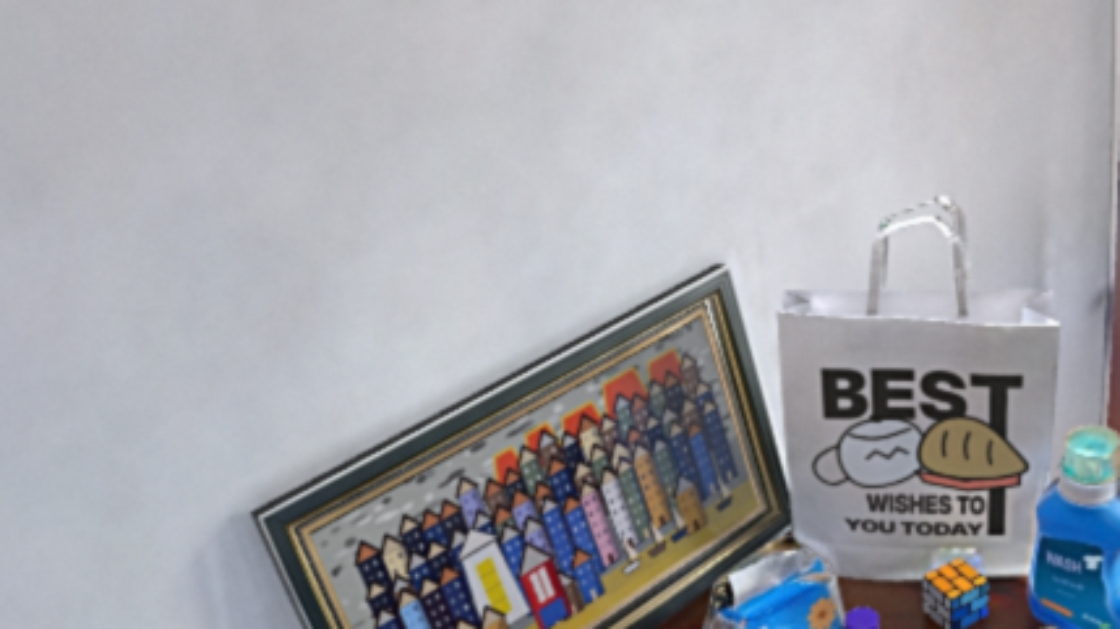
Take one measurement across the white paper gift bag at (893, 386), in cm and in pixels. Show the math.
Real size: about 29.2 cm
Edges: (781, 383), (1054, 392)
Size in pixels = sqrt((1054 - 781)^2 + (392 - 383)^2) = 273 px
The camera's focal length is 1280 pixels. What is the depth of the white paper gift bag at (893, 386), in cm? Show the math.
Distance from the camera = focal length * real size / size in pixels = 1280 * 29.2 / 273 = 136.9 cm
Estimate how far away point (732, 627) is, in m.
1.31
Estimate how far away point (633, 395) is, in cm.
139.5
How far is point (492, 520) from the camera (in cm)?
127.1
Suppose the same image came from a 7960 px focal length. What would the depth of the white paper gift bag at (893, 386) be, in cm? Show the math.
Distance from the camera = focal length * real size / size in pixels = 7960 * 29.2 / 273 = 851.4 cm
